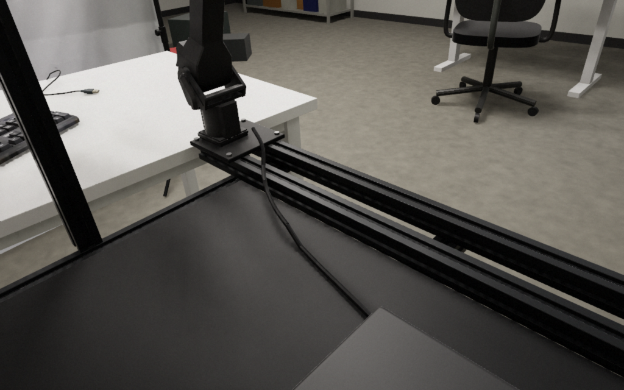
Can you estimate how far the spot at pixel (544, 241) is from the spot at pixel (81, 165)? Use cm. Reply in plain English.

Looks like 159.0 cm.

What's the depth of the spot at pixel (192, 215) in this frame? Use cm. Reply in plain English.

Approximately 61.2 cm.

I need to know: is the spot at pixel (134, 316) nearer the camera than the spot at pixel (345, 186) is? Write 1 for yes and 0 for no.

1

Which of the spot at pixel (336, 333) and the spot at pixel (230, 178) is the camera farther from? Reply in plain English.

Farther: the spot at pixel (230, 178)

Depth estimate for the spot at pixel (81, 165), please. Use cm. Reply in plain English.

Approximately 73.3 cm.

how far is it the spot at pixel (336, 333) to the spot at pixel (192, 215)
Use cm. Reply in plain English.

That's roughly 29.0 cm.

